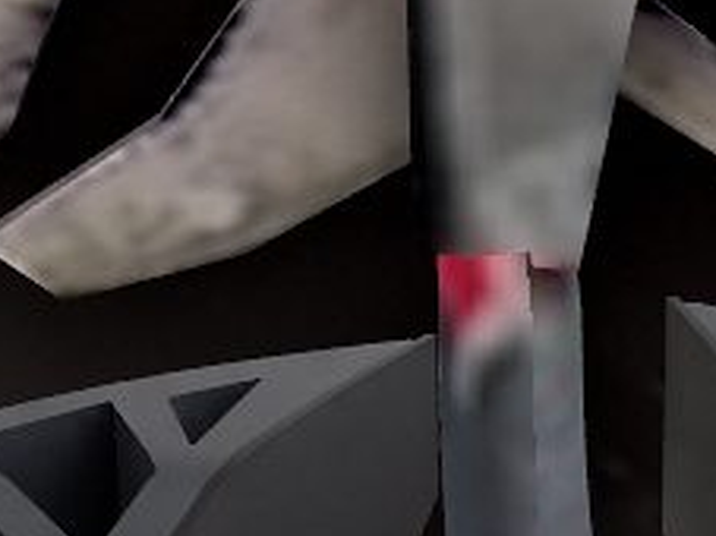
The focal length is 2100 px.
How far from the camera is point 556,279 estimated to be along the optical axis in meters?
0.148

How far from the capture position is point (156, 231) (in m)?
0.152

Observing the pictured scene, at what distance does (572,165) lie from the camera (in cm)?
14.5

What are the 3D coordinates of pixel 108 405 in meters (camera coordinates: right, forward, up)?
(-0.013, 0.108, -0.007)

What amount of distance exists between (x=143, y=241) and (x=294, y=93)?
1.5 centimetres

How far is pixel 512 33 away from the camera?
143 mm

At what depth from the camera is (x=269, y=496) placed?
0.318ft

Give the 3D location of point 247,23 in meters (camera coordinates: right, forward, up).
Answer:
(-0.008, 0.148, 0.017)

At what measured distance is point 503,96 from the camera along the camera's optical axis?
0.144 metres

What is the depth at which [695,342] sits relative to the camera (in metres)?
0.117

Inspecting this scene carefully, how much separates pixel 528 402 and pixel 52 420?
53mm

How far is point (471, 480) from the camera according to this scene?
0.153m

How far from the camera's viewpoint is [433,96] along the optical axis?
0.473 ft

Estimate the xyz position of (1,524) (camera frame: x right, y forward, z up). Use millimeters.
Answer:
(-14, 87, -10)
